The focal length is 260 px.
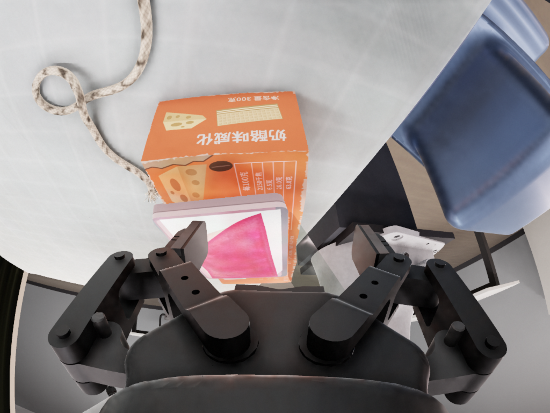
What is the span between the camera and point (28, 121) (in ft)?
0.438

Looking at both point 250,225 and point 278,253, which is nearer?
point 250,225

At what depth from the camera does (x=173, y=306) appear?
85 mm

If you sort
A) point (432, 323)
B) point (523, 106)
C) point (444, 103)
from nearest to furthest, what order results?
point (432, 323)
point (523, 106)
point (444, 103)

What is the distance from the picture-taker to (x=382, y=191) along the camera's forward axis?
367 mm

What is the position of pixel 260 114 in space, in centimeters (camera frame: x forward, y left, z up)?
(13.3, 0.8, 4.9)

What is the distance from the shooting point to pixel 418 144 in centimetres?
33.6

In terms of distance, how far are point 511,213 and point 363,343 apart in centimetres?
33.3

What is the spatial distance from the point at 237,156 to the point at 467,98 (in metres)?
0.304

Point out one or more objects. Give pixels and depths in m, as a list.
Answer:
- beige rope (143, 4): 0.087 m

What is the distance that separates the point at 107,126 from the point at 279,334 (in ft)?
0.578

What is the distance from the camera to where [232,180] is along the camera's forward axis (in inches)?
5.30

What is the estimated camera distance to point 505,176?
0.200 metres

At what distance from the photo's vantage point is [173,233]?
0.523 ft

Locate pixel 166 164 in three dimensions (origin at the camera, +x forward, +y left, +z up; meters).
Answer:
(0.120, 0.053, 0.021)

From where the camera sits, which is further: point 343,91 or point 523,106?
point 523,106

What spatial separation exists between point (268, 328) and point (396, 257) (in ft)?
0.205

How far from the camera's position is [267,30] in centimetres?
11.2
